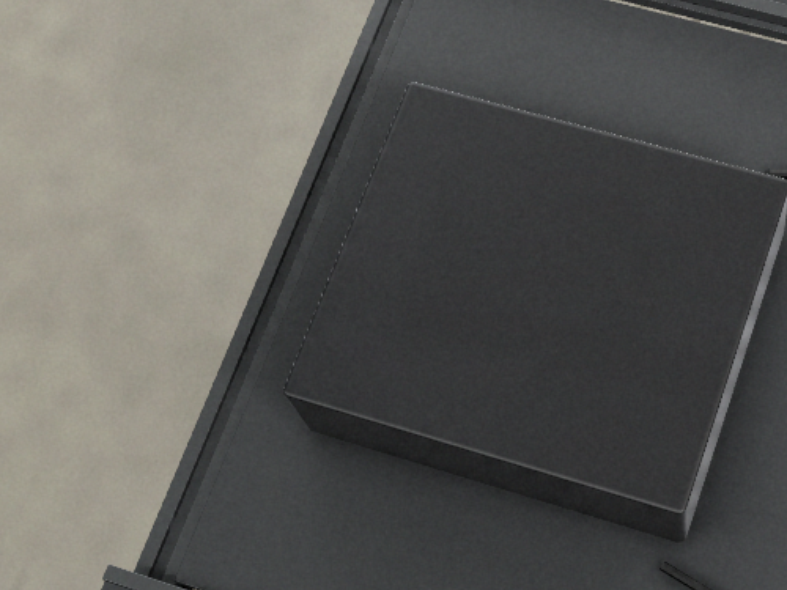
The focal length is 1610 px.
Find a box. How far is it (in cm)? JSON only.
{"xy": [487, 225], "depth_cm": 101.9}
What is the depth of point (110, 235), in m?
1.949
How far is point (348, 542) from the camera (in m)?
1.031
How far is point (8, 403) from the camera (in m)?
1.887
